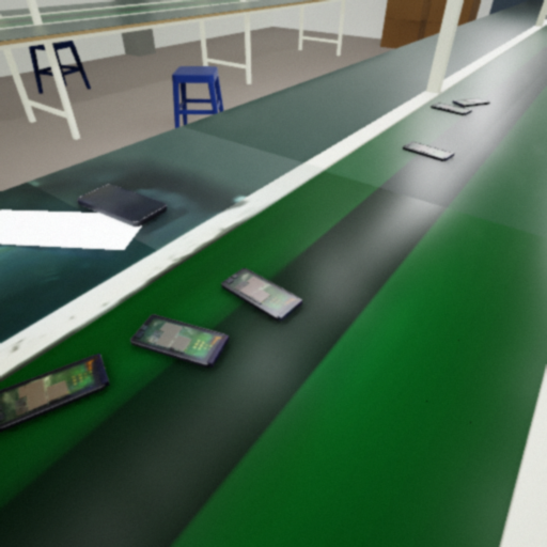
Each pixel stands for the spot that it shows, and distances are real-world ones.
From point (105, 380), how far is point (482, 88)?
1.63m

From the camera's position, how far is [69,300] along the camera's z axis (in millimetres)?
559

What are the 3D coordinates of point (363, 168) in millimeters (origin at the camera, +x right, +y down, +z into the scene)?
(209, -243, 922)

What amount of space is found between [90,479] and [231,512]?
13.8 centimetres

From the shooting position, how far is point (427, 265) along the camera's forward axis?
2.086ft

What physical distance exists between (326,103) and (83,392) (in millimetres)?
1168

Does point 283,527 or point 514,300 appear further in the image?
point 514,300

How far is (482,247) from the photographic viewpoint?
67.6cm

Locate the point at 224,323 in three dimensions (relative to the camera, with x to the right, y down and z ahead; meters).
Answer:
(-0.065, 0.066, 0.534)

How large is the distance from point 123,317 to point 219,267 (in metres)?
0.16

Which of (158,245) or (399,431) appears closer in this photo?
(399,431)

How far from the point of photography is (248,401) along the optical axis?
0.44 m

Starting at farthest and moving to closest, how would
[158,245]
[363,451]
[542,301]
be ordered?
1. [158,245]
2. [542,301]
3. [363,451]

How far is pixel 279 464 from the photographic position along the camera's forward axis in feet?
1.27

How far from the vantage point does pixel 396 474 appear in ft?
1.25

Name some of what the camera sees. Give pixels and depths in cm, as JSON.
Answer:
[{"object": "white paper sheet", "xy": [76, 236], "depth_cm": 68.1}, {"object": "white conveyor side rail", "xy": [18, 357], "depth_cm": 47.9}, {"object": "smartphone", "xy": [113, 199], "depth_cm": 76.3}]

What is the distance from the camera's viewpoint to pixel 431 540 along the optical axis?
338 mm

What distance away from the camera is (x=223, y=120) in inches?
45.81
